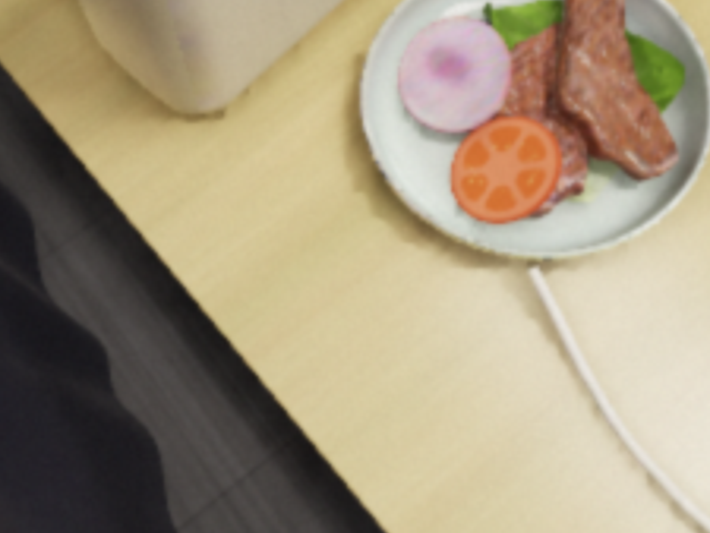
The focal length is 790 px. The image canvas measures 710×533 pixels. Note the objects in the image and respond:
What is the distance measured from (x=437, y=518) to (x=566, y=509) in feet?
0.234

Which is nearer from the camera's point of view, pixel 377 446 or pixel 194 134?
pixel 377 446

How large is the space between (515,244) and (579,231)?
0.130 ft

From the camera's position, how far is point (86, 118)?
1.731 ft

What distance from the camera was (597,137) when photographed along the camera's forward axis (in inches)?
19.34

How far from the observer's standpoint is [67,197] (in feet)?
4.223

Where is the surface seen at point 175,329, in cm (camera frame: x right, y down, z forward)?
(-28.8, 10.0, 122.2)

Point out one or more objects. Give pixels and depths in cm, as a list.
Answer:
- onion slice (468, 61): 52.1 cm
- brown cutlet (591, 96): 49.7 cm
- white toaster (194, 23): 42.7 cm
- pale plate (411, 165): 51.7 cm

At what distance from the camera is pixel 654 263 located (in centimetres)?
50.3

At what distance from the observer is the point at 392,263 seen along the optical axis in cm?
50.0

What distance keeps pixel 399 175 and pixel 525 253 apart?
0.094 metres

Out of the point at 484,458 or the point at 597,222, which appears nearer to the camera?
the point at 484,458

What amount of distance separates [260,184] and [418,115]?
11.1 centimetres

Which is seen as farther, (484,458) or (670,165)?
(670,165)

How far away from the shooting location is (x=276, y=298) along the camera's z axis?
492 millimetres

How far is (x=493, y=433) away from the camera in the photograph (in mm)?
470

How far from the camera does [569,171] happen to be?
497mm

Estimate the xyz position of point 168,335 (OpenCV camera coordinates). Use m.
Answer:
(-0.297, 0.110, 1.218)
